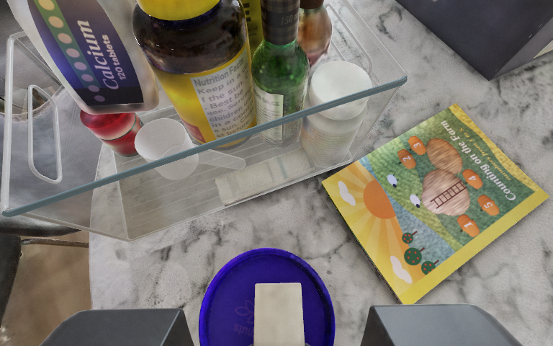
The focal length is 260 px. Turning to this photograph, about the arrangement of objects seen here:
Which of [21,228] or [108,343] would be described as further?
[21,228]

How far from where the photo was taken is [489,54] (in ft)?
1.034

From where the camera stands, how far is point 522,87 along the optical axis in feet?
1.072

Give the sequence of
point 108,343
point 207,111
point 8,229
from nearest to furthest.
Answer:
point 108,343 → point 207,111 → point 8,229

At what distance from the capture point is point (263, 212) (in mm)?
265

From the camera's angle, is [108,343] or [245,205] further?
[245,205]

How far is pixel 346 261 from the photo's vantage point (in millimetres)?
244

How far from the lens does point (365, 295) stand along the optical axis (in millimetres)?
232

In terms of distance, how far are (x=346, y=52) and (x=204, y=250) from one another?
307 millimetres

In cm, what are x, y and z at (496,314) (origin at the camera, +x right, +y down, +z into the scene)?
(19.0, 12.2, 22.5)

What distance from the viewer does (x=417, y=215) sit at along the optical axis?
0.251 meters

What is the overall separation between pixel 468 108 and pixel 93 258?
44.1 centimetres

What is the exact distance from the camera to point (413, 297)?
224 mm

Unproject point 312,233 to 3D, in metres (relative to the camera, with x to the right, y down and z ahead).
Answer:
(0.035, 0.060, 0.255)

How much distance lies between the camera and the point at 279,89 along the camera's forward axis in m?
0.202

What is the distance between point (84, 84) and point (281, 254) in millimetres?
200

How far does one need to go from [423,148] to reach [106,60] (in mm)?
299
